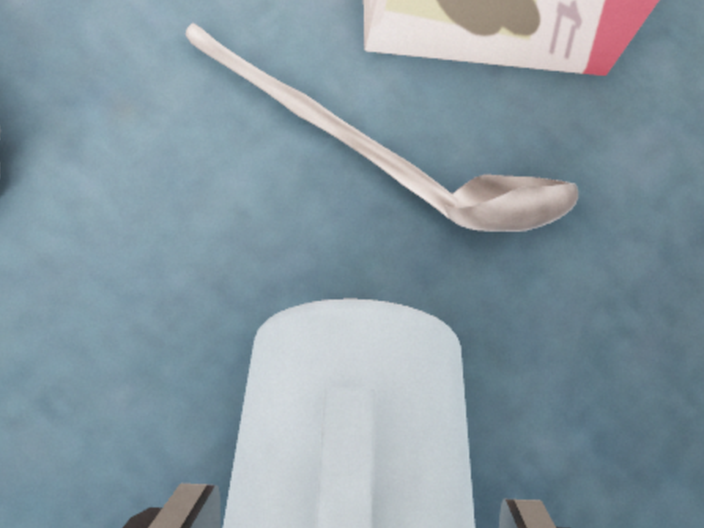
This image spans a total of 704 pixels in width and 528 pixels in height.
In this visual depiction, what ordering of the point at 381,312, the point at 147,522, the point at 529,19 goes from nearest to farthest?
the point at 147,522 → the point at 381,312 → the point at 529,19

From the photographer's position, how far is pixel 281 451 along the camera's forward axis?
0.211 metres

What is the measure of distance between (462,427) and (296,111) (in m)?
0.146

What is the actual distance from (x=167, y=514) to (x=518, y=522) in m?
0.059

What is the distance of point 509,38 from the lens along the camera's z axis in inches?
13.03

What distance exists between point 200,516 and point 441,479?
92 millimetres

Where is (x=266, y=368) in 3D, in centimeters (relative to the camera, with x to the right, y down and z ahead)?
(-2.4, 3.0, 23.1)

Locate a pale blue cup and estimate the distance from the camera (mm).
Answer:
[385, 448], 207 mm

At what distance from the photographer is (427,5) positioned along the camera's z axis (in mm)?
315

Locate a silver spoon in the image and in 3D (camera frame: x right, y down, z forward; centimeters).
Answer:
(526, 197), at (6.1, -2.3, 28.9)

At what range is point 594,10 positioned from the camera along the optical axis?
12.40 inches

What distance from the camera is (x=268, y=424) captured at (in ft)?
0.717

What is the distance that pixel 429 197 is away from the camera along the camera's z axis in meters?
0.308

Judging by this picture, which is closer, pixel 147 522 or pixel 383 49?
pixel 147 522

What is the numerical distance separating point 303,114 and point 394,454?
0.155 m

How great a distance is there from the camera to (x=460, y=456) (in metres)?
0.223

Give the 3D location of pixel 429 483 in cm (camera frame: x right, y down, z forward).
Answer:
(2.0, 5.7, 20.8)

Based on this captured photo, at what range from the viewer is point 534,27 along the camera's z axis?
0.325 metres

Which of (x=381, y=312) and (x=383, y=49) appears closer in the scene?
(x=381, y=312)
